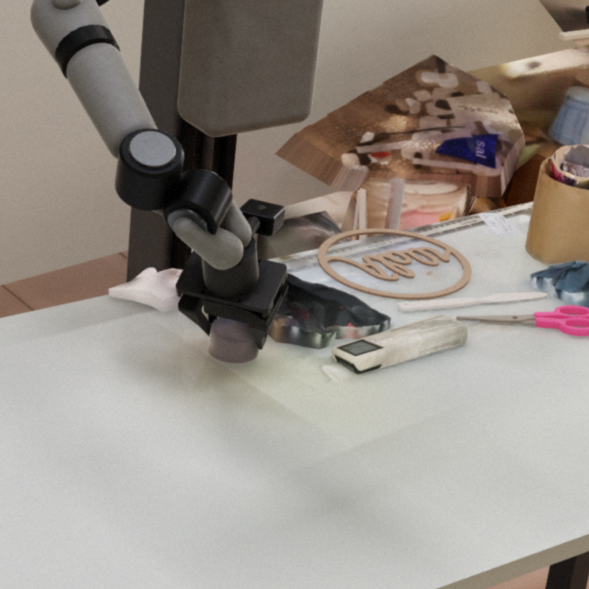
| real distance the brown wooden ring sign at (403, 271) to the long white plastic strip at (474, 301) (meters) | 0.1 |
| the point at (254, 356) z-depth (meters) | 2.0 |
| measured distance the point at (197, 78) to the point at (480, 315) (meters) | 0.5 |
| farther from lens, the point at (117, 127) or the long white plastic strip at (474, 301) | long white plastic strip at (474, 301) |
| distance between the point at (373, 320) and the point at (117, 127) (meters) | 0.4 |
| camera range to the brown wooden ring sign at (403, 271) (meters) | 2.2 |
